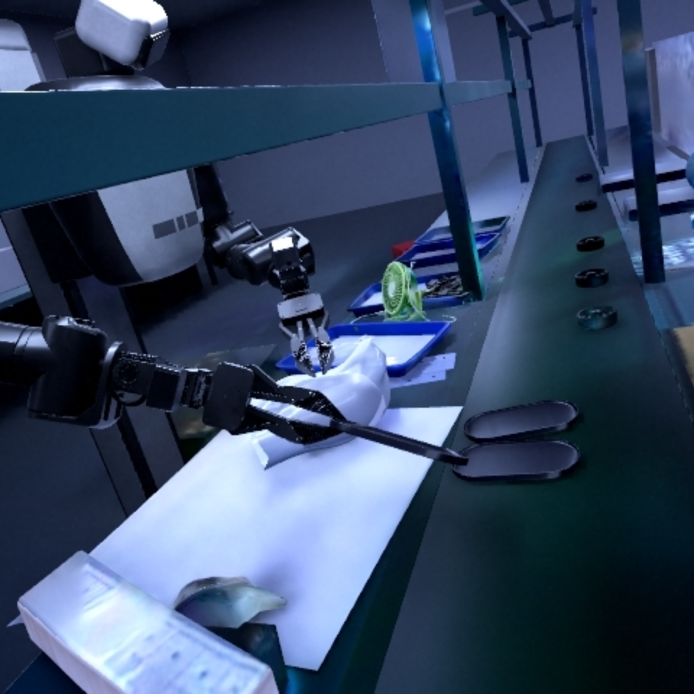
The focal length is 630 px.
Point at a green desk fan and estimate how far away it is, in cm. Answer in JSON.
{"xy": [395, 276], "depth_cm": 154.3}
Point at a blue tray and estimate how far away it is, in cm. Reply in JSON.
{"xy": [378, 308], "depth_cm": 171.3}
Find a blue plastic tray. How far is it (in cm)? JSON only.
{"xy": [344, 328], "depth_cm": 158.3}
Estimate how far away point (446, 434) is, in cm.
101.3
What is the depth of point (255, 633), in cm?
68.7
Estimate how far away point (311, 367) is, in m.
1.030
